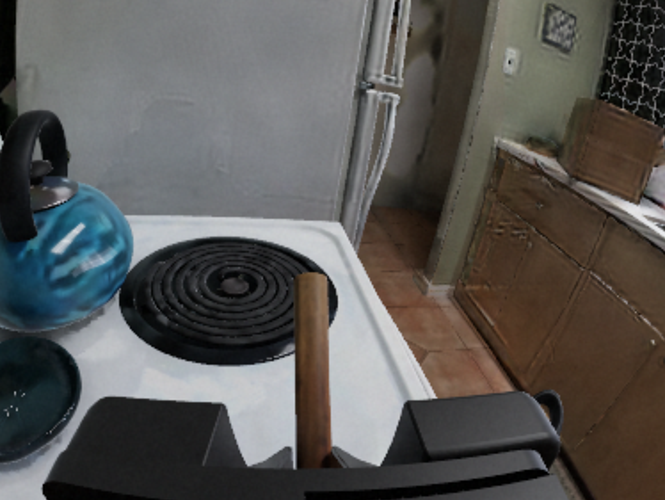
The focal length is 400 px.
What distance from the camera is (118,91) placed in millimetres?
642

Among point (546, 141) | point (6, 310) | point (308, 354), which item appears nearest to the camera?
point (308, 354)

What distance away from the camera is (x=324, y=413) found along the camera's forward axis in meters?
0.141

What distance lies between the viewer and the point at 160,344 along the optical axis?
33.7 cm

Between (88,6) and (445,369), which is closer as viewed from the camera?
(88,6)

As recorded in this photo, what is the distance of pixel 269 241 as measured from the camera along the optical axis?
555 mm

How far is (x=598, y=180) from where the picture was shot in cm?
130.4

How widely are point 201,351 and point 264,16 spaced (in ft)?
1.970

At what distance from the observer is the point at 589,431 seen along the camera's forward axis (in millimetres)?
1154

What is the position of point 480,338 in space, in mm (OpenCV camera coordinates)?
(763, 441, 1928)

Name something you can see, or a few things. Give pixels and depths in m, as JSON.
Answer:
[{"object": "cardboard box", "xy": [626, 164], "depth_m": 1.233}, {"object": "blue kettle", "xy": [61, 260], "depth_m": 0.291}, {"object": "cabinet door", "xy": [651, 426], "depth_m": 0.910}, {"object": "wooden spoon", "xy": [310, 397], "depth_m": 0.142}, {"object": "small dark teal dish", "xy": [8, 392], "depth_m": 0.241}, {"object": "cabinet drawer", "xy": [548, 217], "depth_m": 1.502}]

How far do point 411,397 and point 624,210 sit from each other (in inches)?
48.92

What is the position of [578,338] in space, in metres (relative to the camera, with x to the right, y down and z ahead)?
(0.919, 0.310, 1.278)

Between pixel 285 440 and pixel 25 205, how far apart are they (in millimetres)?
280

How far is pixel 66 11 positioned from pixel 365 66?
23.03 inches

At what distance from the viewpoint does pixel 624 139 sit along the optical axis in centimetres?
119.8

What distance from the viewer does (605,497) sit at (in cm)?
99.9

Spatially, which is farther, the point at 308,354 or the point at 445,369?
the point at 445,369
